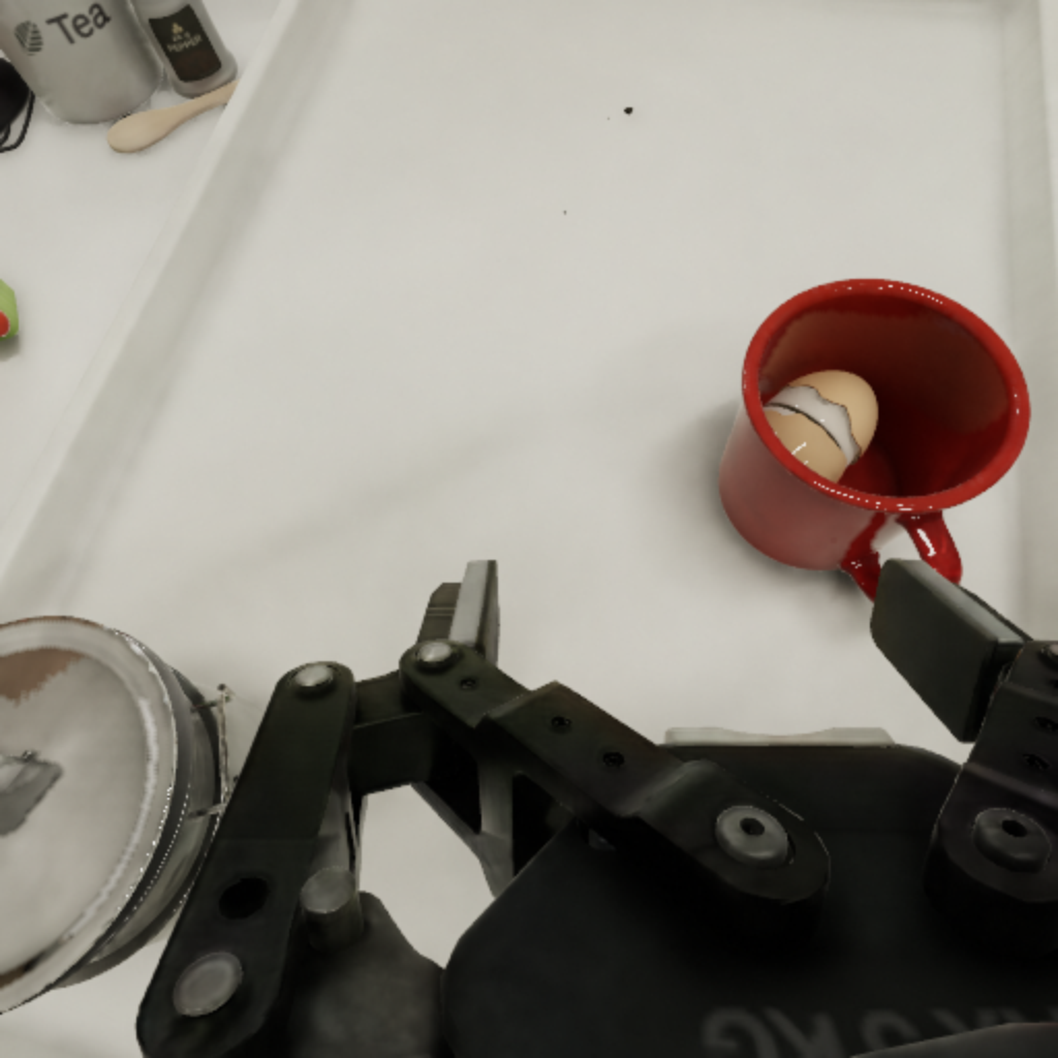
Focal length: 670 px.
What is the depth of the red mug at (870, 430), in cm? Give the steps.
True size ≈ 11.0 cm
Edges: (811, 570), (931, 289)
Size in the image = √((931 − 811)² + (570 − 289)²) = 306 px
Depth = focal length × true size / size in the image = 670 × 11.0 / 306 = 24.1 cm
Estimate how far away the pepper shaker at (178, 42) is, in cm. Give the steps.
True size ≈ 3.9 cm
Edges: (157, 53), (214, 25)
Size in the image = √((214 − 157)² + (53 − 25)²) = 64 px
Depth = focal length × true size / size in the image = 670 × 3.9 / 64 = 40.8 cm
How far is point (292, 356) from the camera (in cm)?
34.9
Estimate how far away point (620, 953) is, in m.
0.06
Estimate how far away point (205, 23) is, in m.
0.41
